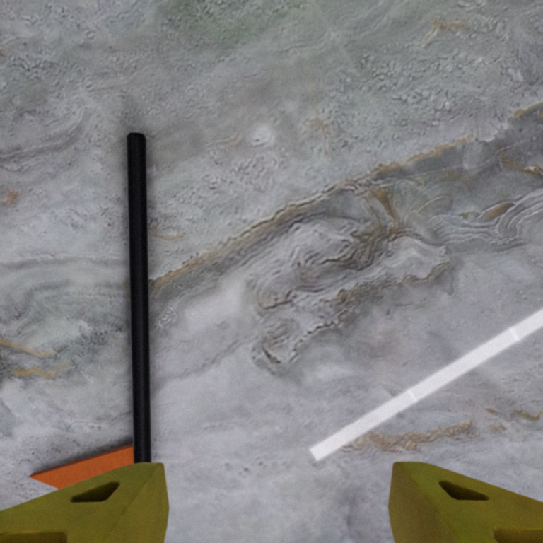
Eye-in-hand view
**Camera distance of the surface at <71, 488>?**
60 millimeters

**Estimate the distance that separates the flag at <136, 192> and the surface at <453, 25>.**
157 millimeters

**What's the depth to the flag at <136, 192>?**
174 millimeters

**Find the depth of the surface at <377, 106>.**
176 millimeters

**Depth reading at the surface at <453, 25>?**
172 millimeters

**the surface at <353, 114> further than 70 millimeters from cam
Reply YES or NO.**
YES

